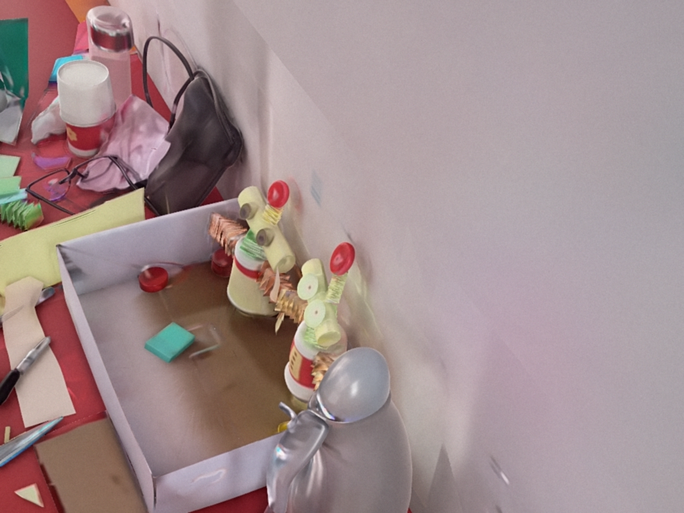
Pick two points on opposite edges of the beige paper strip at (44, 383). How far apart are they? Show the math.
Physical size ≈ 5.5 cm
Edge pixels: (16, 392), (64, 378)
Size in pixels = √((64 - 16)² + (392 - 378)²) = 50 px
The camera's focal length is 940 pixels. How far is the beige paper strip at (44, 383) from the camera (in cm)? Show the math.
Distance = focal length × physical size / size in pixels = 940 × 5.5 / 50 = 103.4 cm
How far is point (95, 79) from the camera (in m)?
1.350
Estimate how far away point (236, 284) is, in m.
1.159
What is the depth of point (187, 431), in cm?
105.2
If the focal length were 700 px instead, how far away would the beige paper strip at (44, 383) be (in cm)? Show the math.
Distance = focal length × physical size / size in pixels = 700 × 5.5 / 50 = 77.0 cm
